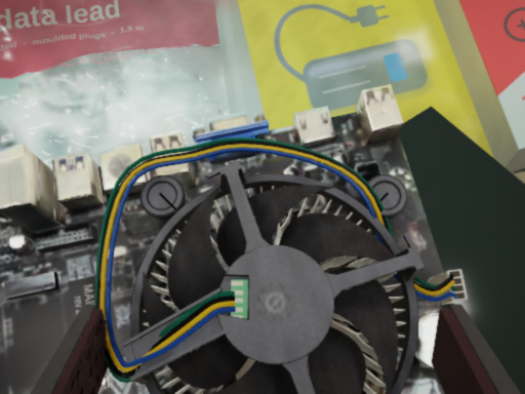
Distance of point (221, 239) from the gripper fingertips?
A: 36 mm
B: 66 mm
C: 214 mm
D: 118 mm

A

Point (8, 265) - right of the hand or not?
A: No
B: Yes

A

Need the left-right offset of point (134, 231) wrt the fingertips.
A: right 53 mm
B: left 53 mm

B

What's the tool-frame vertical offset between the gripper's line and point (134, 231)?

Up 2 mm.

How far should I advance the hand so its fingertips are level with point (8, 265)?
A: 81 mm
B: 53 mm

B

